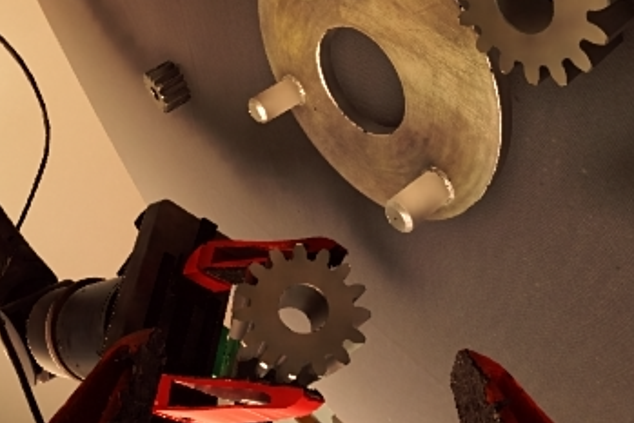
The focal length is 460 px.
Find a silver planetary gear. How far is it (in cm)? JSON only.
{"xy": [307, 354], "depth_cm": 13.0}
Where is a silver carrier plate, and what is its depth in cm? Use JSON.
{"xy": [422, 166], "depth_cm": 17.6}
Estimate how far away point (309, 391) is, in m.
0.128
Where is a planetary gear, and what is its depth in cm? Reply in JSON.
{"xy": [504, 6], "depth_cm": 8.5}
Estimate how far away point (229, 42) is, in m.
0.264
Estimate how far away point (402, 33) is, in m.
0.138
